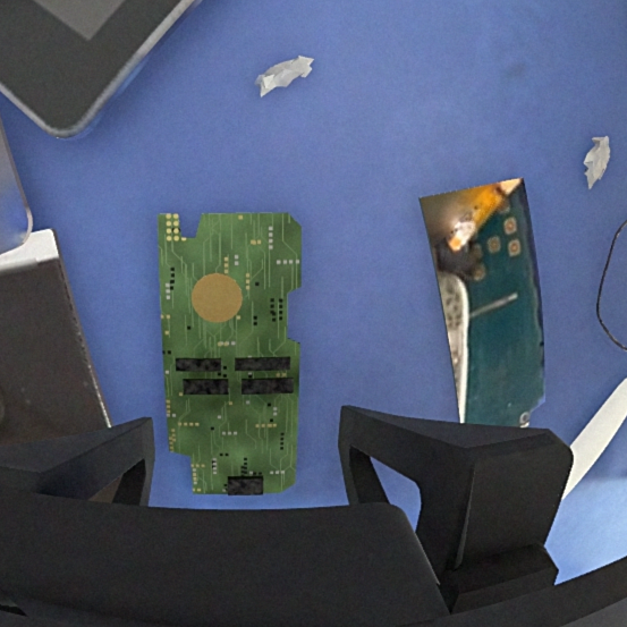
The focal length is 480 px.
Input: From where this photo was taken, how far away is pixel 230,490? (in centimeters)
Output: Around 15.8 centimeters.
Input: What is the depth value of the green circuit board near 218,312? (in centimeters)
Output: It's 14.2 centimeters away.
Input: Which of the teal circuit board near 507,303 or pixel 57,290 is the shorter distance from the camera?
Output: Pretty sure it's pixel 57,290.
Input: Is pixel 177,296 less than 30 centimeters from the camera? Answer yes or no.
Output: Yes.
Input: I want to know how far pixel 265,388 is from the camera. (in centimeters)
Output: The camera is 15.0 centimeters from pixel 265,388.
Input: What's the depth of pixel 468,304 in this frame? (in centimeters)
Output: The camera is 15.5 centimeters from pixel 468,304.
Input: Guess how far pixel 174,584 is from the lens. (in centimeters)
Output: 4.9 centimeters from the camera.
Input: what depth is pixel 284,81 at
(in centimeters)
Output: Around 12.7 centimeters.
